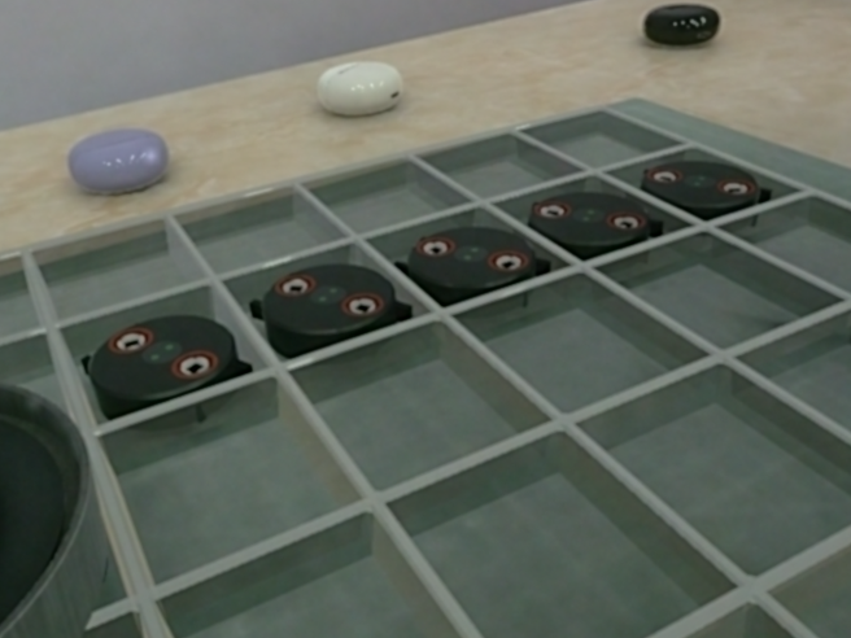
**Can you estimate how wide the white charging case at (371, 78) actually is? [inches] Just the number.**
2

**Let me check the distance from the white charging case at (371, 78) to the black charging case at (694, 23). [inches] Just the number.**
9

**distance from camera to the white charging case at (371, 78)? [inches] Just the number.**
19

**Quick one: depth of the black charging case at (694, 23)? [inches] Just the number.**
21

